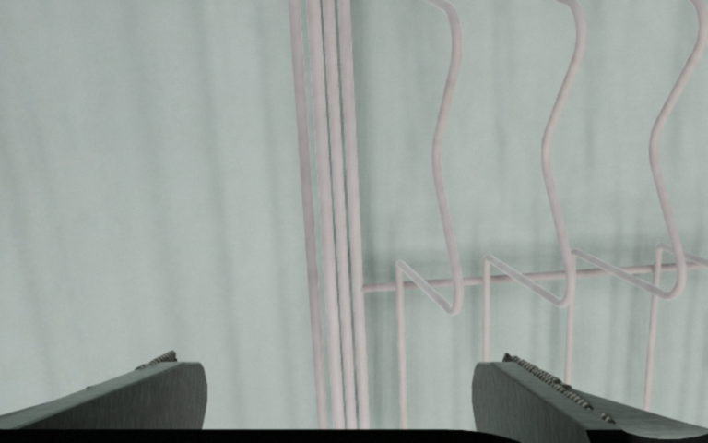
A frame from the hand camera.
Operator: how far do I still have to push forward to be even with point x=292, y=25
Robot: 4.4 cm forward.
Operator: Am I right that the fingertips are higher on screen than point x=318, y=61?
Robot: No.
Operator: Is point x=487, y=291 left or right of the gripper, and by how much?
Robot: Something like 5.0 cm to the right.
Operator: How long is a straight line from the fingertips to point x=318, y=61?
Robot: Point x=318, y=61 is 7.4 cm away.
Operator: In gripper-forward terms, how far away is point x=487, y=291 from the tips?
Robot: Still 10.1 cm.
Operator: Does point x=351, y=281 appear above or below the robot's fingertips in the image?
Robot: Point x=351, y=281 appears above the robot's fingertips in the image.
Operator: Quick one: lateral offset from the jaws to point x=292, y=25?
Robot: Close to 0.8 cm to the left.
